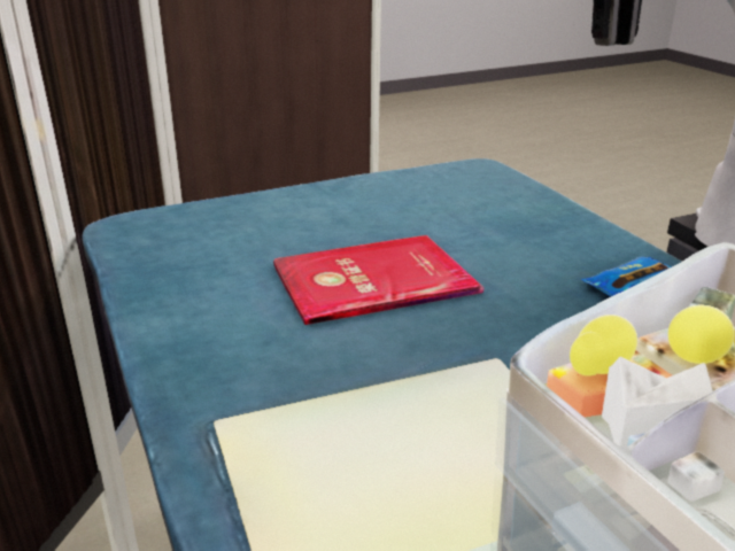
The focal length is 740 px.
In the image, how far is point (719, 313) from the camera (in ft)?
1.27

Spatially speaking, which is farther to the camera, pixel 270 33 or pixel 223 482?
pixel 270 33

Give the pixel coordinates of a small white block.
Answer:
[685, 478]

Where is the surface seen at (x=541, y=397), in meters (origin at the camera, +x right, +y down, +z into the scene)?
(0.090, 0.063, 0.381)

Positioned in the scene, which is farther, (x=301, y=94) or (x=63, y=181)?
(x=301, y=94)

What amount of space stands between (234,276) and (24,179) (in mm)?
307

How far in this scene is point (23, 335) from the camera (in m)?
0.98

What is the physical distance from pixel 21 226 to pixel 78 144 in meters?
0.18

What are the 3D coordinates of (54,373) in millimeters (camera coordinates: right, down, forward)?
(-450, 141, 1060)

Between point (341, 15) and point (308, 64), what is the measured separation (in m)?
0.13

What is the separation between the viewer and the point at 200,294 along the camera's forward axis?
34.18 inches

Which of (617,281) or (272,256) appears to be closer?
(617,281)

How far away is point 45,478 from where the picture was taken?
3.497 ft

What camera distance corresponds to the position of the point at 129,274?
909 millimetres

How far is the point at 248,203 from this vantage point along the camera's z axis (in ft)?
3.64

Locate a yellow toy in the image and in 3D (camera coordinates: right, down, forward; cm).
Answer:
[595,356], at (11.6, 4.1, 37.6)

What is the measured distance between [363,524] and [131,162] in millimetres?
942

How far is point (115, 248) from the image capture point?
97.3cm

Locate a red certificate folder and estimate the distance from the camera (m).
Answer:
(368, 268), 0.911 m

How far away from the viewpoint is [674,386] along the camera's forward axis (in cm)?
36.5

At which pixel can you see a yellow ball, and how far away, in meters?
(703, 333), 0.382 meters
